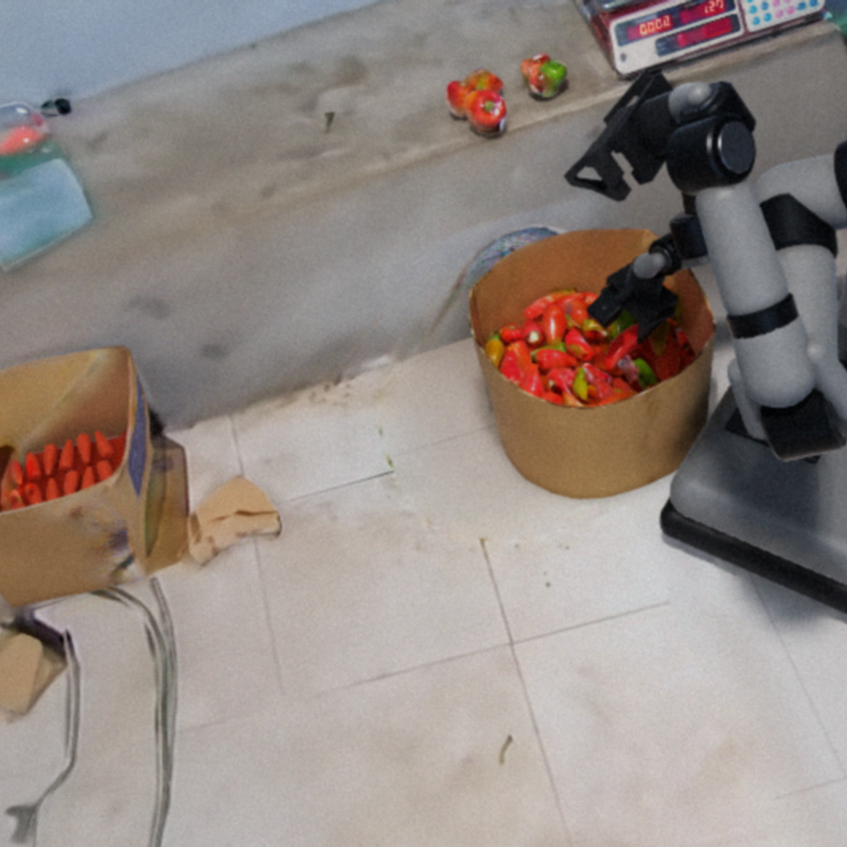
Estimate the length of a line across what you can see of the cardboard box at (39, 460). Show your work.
True span ≈ 42.9 cm
Edges: (20, 364), (68, 595)
Span in the image = √((68 − 20)² + (595 − 364)²) = 236 px
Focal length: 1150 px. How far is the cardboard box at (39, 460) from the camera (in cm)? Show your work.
Depth = focal length × true span ÷ span in the image = 1150 × 42.9 ÷ 236 = 209.0 cm
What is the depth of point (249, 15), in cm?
210.9
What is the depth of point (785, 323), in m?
1.089
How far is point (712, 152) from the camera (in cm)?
103.4
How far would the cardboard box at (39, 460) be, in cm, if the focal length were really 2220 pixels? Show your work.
Depth = focal length × true span ÷ span in the image = 2220 × 42.9 ÷ 236 = 403.6 cm
